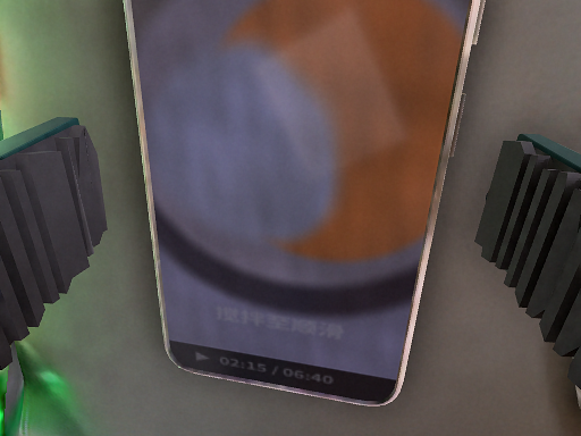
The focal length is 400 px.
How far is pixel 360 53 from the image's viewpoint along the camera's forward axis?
8.5 cm

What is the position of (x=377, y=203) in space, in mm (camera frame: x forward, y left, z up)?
(98, -21, 3)

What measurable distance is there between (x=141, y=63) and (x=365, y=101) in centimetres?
5.4

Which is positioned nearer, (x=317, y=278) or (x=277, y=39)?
(x=277, y=39)

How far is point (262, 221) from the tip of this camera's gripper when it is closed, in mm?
27

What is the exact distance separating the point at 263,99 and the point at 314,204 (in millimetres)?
28

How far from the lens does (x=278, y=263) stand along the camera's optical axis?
0.110 meters

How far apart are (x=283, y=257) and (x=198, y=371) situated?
0.055 meters

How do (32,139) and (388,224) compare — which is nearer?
(32,139)

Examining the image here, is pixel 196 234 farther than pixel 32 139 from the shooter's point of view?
Yes

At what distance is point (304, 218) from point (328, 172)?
1.4cm

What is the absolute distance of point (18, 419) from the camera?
6.67 inches

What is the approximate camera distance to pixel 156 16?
0.091 m

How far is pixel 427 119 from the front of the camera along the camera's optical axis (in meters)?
0.088

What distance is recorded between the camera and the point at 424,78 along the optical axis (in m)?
0.085

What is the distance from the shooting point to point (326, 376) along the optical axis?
0.123 meters

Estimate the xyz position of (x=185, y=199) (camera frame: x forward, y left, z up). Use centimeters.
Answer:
(10.8, 2.8, 0.5)

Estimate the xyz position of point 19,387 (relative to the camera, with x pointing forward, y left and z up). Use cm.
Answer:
(16.8, 11.4, -7.1)

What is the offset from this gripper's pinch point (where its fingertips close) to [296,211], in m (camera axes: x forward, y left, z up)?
(0.021, 0.000, -0.005)

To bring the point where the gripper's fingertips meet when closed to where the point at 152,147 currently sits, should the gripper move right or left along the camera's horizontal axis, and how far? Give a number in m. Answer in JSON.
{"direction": "left", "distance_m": 0.037}

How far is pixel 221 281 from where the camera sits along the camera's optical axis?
0.116 meters

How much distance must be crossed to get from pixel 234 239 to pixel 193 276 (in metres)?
0.019

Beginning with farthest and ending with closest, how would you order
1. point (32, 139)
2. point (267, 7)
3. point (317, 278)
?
point (317, 278) → point (267, 7) → point (32, 139)

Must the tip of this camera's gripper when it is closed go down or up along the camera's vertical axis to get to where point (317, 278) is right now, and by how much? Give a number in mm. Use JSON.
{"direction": "down", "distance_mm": 23}

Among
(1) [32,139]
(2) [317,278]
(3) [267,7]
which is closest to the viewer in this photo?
(1) [32,139]

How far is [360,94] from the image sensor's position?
8.9 cm
